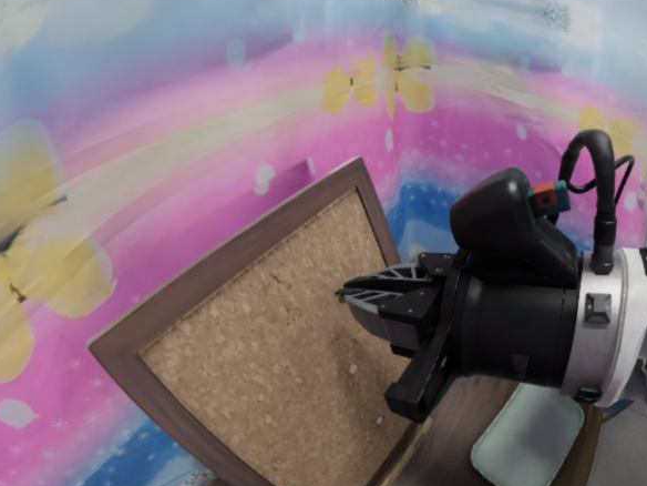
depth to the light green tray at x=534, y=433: 39.3 centimeters
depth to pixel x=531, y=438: 38.6 centimeters
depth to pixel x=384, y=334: 18.4 centimeters
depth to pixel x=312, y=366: 26.8 centimeters
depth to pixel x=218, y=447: 19.6 centimeters
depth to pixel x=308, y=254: 26.9 centimeters
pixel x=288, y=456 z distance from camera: 24.4 centimeters
